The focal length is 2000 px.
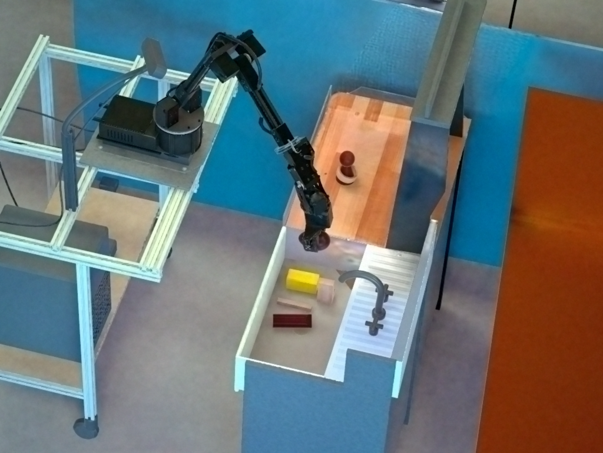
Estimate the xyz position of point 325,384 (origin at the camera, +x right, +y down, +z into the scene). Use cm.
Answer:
(4.3, 28.8, 365.2)

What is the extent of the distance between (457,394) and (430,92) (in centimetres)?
94.9

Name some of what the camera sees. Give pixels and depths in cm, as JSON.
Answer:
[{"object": "yellow block", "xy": [298, 278], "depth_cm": 389.4}]

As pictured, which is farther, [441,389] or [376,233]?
[441,389]

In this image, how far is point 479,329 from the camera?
14.585 ft

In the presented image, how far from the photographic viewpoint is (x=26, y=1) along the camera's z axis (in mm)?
5102

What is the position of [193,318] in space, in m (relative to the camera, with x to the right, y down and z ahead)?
(-0.239, 0.202, 4.430)

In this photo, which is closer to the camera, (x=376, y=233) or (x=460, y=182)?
(x=376, y=233)

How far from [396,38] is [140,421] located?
3.175ft

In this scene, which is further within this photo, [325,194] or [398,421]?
[398,421]

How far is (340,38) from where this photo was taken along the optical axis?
415.2cm

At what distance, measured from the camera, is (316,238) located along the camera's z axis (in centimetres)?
372.7

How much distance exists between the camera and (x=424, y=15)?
13.359 feet

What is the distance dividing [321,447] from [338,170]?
1.828ft

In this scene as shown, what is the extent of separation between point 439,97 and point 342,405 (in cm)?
59.1

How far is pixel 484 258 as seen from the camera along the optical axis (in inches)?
179.56

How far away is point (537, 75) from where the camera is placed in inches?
161.25

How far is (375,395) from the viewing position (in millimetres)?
3637
